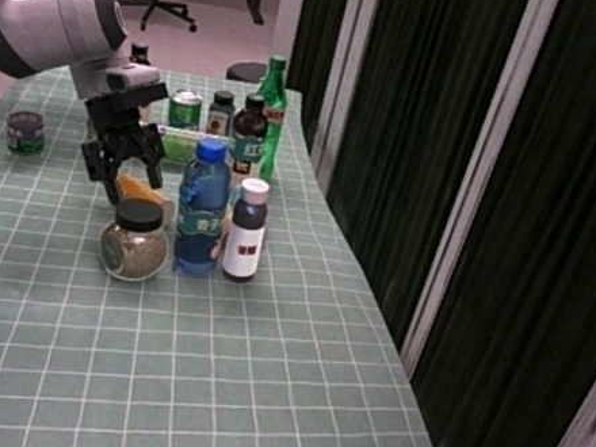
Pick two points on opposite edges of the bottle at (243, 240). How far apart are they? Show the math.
Physical span ≈ 4.8 cm
Endpoints: (227, 237), (261, 244)
Apparent span = √((261 − 227)² + (244 − 237)²) = 35 px
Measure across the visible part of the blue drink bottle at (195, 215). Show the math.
Physical span ≈ 6.5 cm
Endpoints: (177, 213), (224, 218)
Apparent span = √((224 − 177)² + (218 − 213)²) = 47 px
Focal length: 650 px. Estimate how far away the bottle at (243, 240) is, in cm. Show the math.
Distance from the camera = focal length × physical span / apparent span = 650 × 4.8 / 35 = 89.1 cm
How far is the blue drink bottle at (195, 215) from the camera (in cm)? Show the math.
Distance from the camera = focal length × physical span / apparent span = 650 × 6.5 / 47 = 89.9 cm
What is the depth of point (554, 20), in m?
1.097
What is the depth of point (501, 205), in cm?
120.3
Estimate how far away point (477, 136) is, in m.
1.289
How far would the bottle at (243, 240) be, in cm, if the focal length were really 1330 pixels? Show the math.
Distance from the camera = focal length × physical span / apparent span = 1330 × 4.8 / 35 = 182.4 cm
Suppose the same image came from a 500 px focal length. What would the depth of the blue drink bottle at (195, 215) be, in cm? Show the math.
Distance from the camera = focal length × physical span / apparent span = 500 × 6.5 / 47 = 69.1 cm
